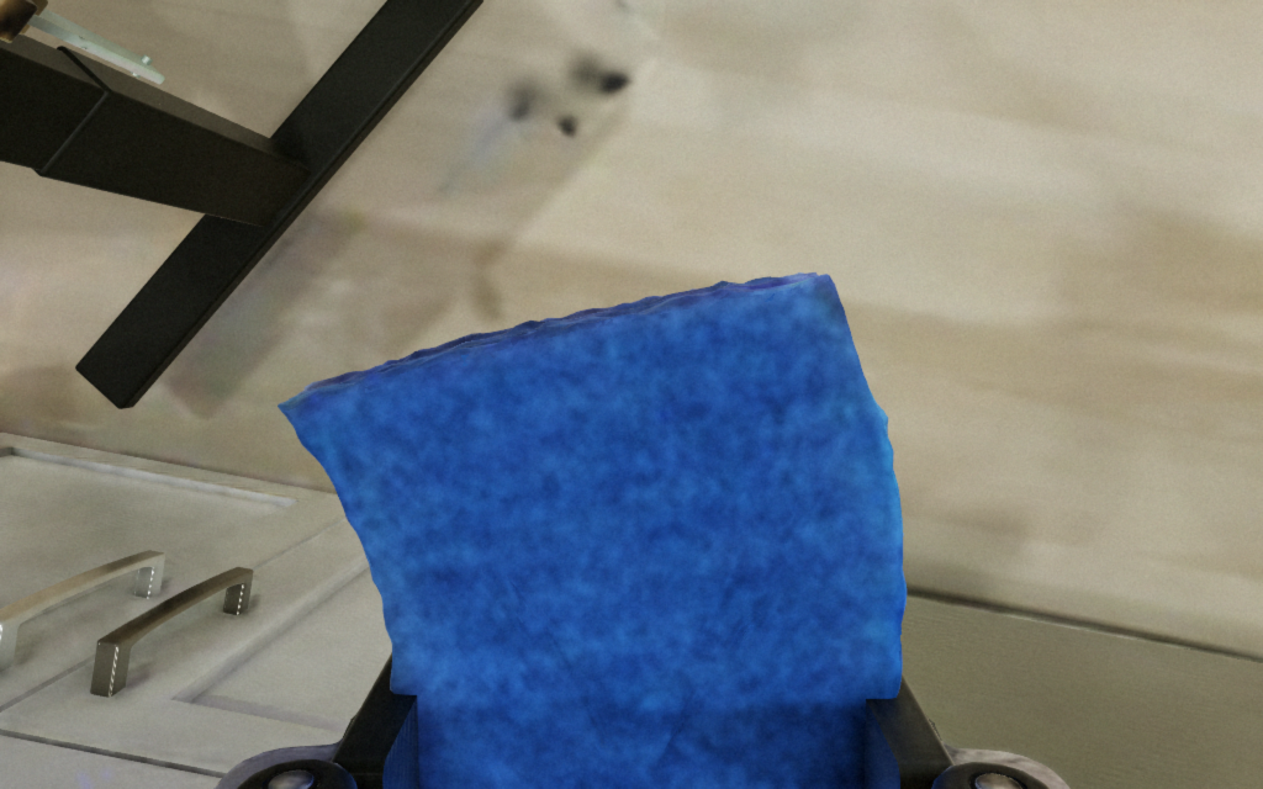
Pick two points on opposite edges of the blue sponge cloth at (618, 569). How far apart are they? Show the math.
Real span: about 6.4 cm
Opposite edges: (383, 618), (901, 512)
Span in the image = sqrt((901 - 383)^2 + (618 - 512)^2) = 529 px
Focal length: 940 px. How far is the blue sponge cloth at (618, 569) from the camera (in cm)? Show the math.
Distance = focal length * real span / span in the image = 940 * 6.4 / 529 = 11.4 cm
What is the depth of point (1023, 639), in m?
0.90
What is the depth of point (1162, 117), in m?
1.05
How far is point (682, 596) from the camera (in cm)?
11.3
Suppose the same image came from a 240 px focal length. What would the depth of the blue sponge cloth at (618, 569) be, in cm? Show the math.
Distance = focal length * real span / span in the image = 240 * 6.4 / 529 = 2.9 cm
